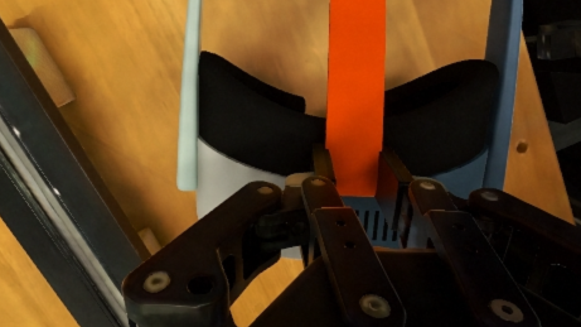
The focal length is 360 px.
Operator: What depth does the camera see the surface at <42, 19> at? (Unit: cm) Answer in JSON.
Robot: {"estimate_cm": 24.7}
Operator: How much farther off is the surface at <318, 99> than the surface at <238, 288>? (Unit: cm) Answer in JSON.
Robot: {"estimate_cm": 16.2}
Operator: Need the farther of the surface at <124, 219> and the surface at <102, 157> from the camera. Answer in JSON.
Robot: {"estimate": "surface at <102, 157>"}
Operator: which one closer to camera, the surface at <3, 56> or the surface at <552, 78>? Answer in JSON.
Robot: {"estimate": "surface at <3, 56>"}
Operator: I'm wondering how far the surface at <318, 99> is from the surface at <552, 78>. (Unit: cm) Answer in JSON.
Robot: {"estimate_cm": 83.0}
